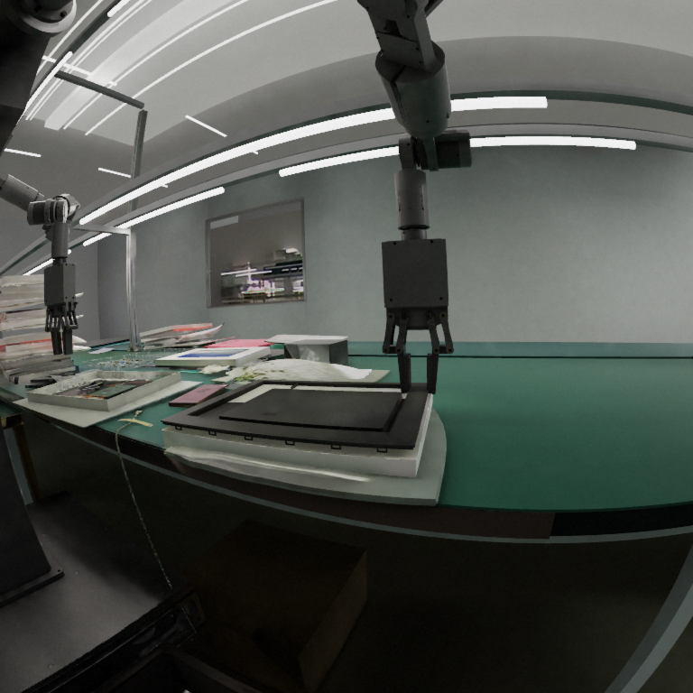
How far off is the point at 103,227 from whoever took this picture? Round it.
142 centimetres
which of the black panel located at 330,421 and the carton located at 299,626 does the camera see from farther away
the carton
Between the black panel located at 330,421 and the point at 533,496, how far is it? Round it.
22 centimetres
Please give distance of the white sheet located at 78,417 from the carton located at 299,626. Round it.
60 centimetres
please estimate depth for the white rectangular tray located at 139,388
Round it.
62 centimetres
